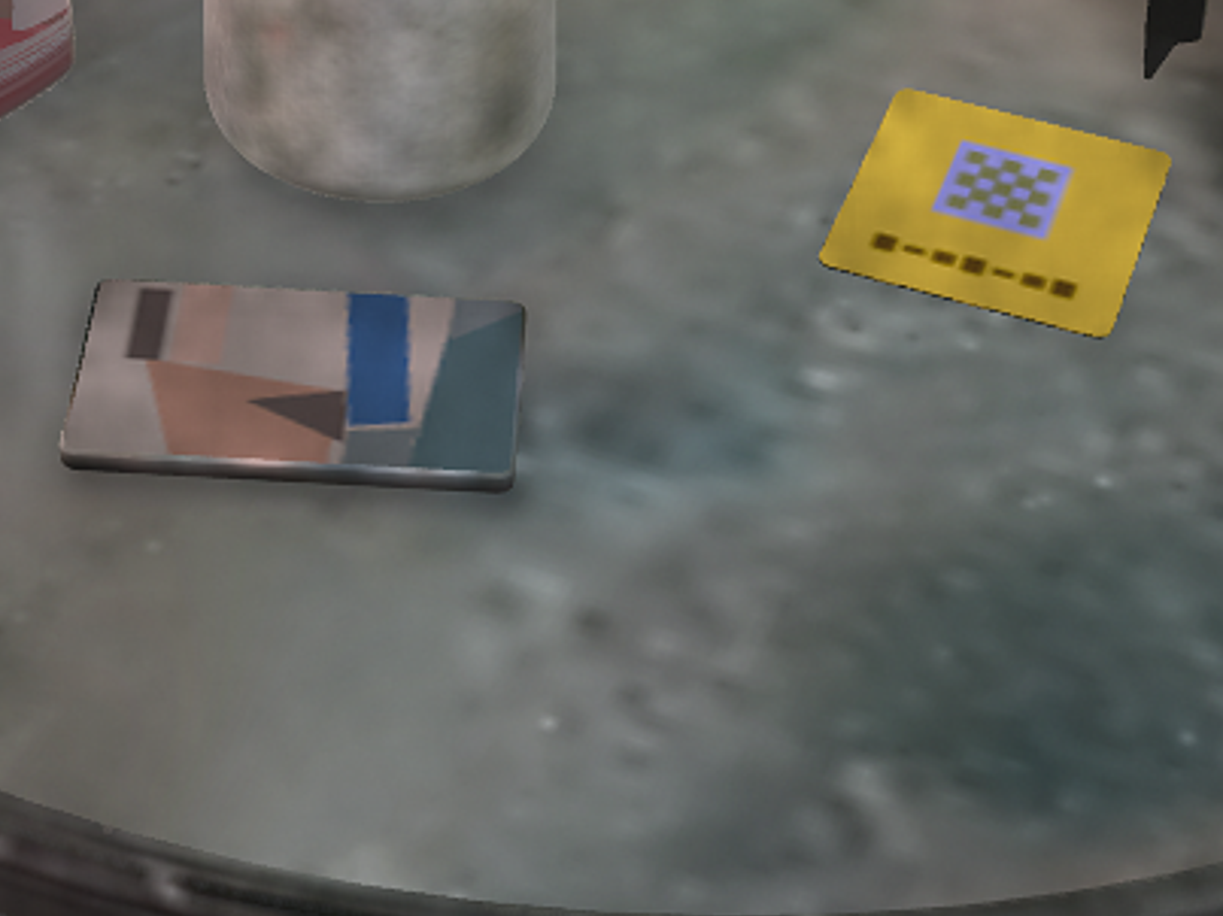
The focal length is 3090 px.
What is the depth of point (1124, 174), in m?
0.834
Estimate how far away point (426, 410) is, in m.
0.743
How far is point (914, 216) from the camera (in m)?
0.816
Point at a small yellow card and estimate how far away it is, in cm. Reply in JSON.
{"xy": [981, 219], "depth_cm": 81.6}
